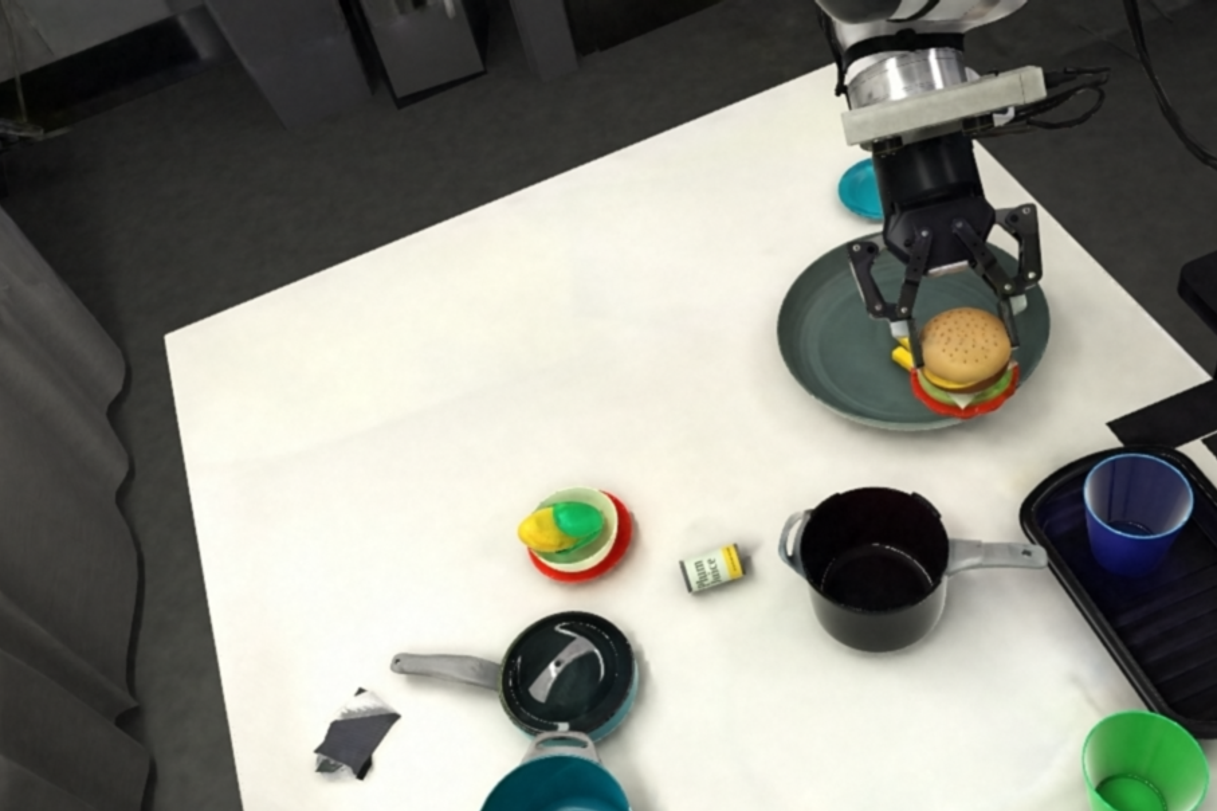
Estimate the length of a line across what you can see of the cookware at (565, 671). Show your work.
True size ≈ 11.2 cm
Edge pixels: (497, 676), (633, 668)
Size in the image = sqrt((633 - 497)^2 + (676 - 668)^2) = 136 px
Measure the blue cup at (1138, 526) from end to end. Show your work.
True size ≈ 9.6 cm
Edge pixels: (1138, 453), (1138, 574)
Size in the image = 574 - 453 = 121 px
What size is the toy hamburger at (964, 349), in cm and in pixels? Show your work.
True size ≈ 8.3 cm
Edge pixels: (964, 307), (964, 418)
Size in the image = 418 - 307 = 111 px
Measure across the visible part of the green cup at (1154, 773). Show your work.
True size ≈ 7.9 cm
Edge pixels: (1087, 787), (1207, 763)
Size in the image = sqrt((1207 - 1087)^2 + (787 - 763)^2) = 122 px
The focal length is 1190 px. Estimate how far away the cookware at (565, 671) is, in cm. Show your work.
Depth = focal length * true size / size in the image = 1190 * 11.2 / 136 = 98.0 cm
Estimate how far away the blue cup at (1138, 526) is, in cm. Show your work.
Depth = focal length * true size / size in the image = 1190 * 9.6 / 121 = 94.4 cm
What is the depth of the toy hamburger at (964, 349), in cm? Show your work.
Depth = focal length * true size / size in the image = 1190 * 8.3 / 111 = 89.0 cm
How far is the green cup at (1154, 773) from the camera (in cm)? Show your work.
Depth = focal length * true size / size in the image = 1190 * 7.9 / 122 = 77.1 cm
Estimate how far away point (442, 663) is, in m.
0.99
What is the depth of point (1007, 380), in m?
0.89
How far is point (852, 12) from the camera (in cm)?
78.4
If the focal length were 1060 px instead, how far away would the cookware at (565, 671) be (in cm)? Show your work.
Depth = focal length * true size / size in the image = 1060 * 11.2 / 136 = 87.3 cm
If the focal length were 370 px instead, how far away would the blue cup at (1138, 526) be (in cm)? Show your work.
Depth = focal length * true size / size in the image = 370 * 9.6 / 121 = 29.4 cm
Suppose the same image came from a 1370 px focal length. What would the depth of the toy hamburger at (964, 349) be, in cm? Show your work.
Depth = focal length * true size / size in the image = 1370 * 8.3 / 111 = 102.4 cm
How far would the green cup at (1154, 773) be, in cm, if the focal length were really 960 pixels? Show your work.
Depth = focal length * true size / size in the image = 960 * 7.9 / 122 = 62.2 cm
